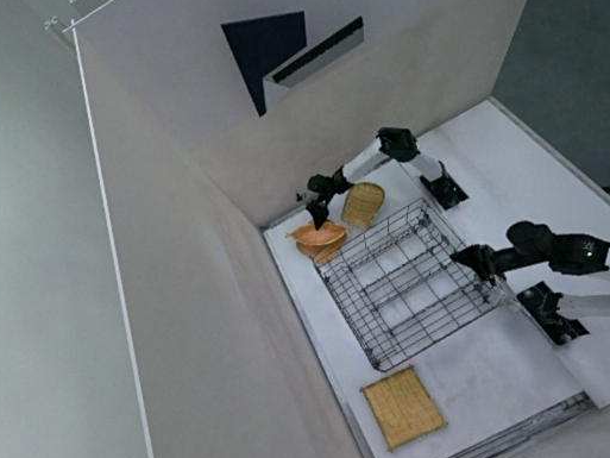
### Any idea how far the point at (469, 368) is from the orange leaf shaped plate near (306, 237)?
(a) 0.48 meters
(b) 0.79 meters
b

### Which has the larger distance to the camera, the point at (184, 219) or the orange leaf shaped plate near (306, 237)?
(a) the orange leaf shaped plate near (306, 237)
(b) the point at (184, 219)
a

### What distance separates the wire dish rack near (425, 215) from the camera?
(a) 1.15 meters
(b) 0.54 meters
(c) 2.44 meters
a

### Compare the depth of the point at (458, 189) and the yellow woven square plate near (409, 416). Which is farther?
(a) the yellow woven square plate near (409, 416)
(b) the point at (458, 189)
b

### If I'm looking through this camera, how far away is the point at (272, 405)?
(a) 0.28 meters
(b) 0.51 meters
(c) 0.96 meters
b

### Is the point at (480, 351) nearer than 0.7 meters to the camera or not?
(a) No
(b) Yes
a

